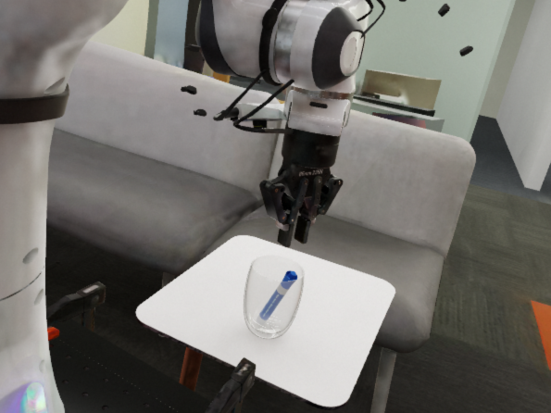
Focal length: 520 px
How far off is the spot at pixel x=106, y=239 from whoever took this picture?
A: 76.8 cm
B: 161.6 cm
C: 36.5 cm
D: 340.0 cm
B

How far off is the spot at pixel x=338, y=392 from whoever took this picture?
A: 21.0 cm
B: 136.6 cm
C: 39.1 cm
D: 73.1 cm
D

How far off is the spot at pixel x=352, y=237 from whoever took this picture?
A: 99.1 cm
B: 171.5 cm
B

